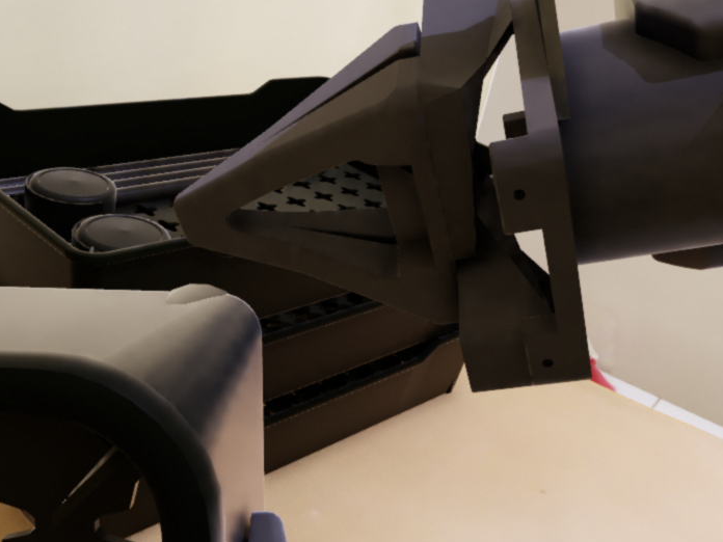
| true distance point column 419, row 325 to point column 623, row 84 | 14.8 inches |
| deeper object, point column 65, row 426 vs point column 600, row 127 | Point column 600, row 127 |
| point column 668, row 239 depth value | 8.4 inches |
| point column 192, row 123 camera depth | 23.8 inches |
| measured depth of point column 419, row 325 | 22.4 inches |
| camera-to-point column 96, row 388 distance | 2.6 inches |
| point column 600, row 127 / point column 668, row 239 distance | 1.3 inches |
| camera depth of point column 623, row 84 | 7.9 inches |
